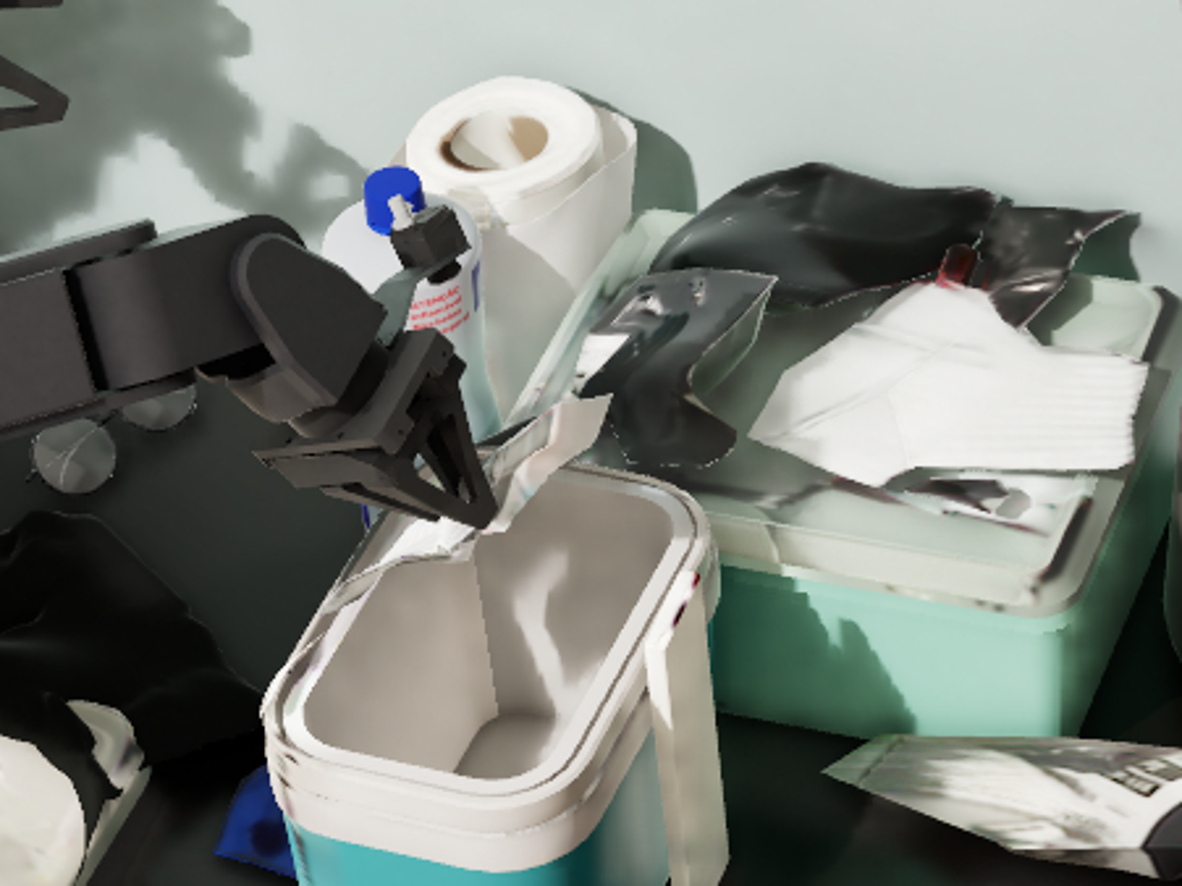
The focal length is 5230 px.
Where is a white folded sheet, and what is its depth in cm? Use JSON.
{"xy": [1049, 404], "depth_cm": 268.8}
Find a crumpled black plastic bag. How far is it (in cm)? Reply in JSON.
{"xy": [640, 347], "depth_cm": 274.7}
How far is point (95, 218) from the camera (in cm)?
309.0
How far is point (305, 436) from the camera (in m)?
2.43
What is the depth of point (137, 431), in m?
3.00
